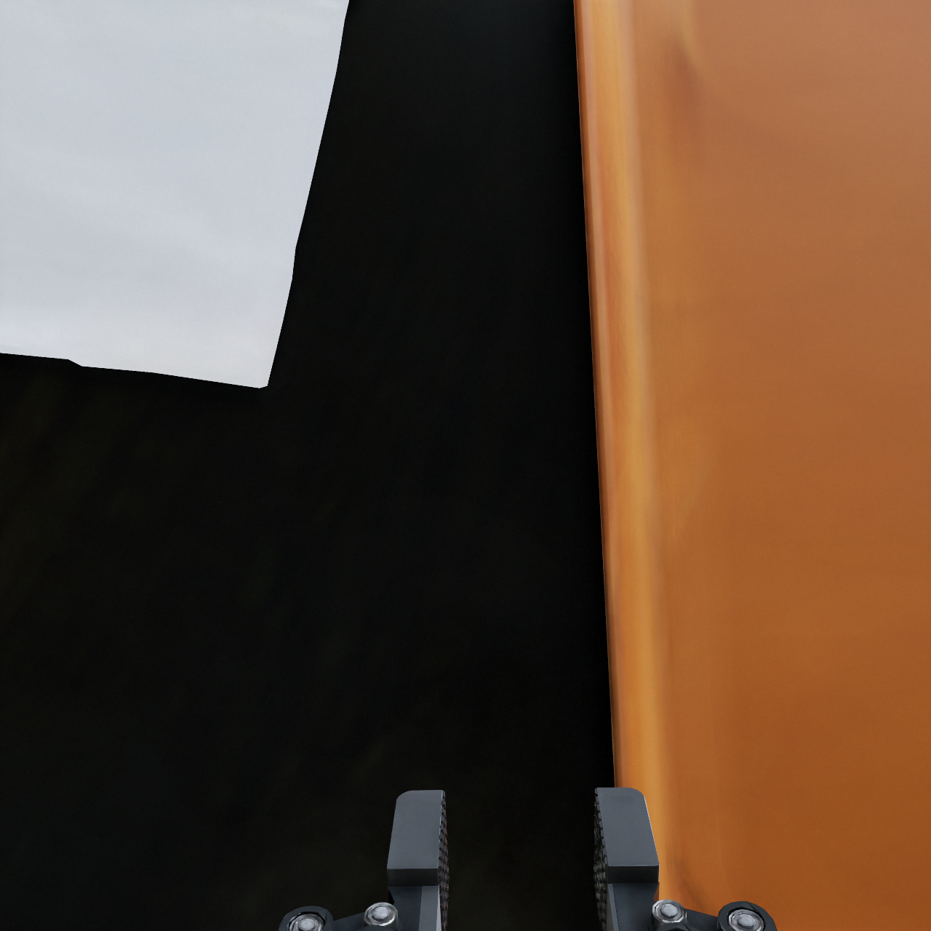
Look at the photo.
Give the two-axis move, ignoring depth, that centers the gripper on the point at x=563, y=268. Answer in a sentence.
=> Shift 13 millimeters right and 75 millimeters up.
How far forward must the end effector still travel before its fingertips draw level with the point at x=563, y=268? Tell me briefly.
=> Approx. 118 millimeters.
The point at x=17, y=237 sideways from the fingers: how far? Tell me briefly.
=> Roughly 123 millimeters left for the point at x=17, y=237.
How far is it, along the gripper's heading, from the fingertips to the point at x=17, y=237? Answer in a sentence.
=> It's 121 millimeters.
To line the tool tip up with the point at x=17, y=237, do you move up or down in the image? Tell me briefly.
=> Should be up.
